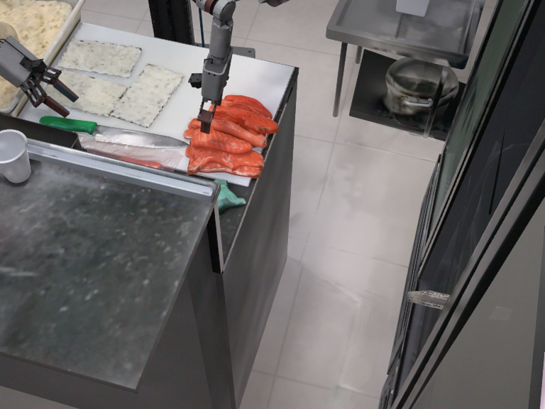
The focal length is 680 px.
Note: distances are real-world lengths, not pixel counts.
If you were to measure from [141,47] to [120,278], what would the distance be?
34.75 inches

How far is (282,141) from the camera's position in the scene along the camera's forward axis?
1792mm

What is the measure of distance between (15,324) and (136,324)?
18.5cm

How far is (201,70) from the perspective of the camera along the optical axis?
174.2 centimetres

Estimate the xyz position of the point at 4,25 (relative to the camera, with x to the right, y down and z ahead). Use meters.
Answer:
(-0.654, -0.437, 1.655)

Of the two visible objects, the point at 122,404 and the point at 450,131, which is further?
the point at 450,131

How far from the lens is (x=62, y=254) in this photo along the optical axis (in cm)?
111.6

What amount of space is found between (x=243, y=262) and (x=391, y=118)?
4.913ft

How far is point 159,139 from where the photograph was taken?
1606mm

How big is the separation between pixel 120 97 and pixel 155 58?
16.1 centimetres

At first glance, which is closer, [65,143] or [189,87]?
[65,143]

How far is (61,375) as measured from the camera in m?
1.98

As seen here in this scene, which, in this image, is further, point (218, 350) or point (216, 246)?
point (218, 350)

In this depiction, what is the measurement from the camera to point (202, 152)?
5.117 ft

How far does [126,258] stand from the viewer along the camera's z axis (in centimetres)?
111.4

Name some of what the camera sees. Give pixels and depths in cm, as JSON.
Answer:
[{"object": "white cutting board", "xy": [188, 106], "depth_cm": 167.1}, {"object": "rice covered sheet", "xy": [155, 84], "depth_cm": 170.1}, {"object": "kitchen knife", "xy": [86, 125], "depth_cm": 160.7}, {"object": "white rice tray", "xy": [51, 55], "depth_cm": 172.3}, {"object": "salmon fillet", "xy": [221, 145], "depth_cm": 154.4}]

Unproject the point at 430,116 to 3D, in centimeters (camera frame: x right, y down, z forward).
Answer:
(65.6, -36.7, 281.7)

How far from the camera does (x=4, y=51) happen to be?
147.9 cm
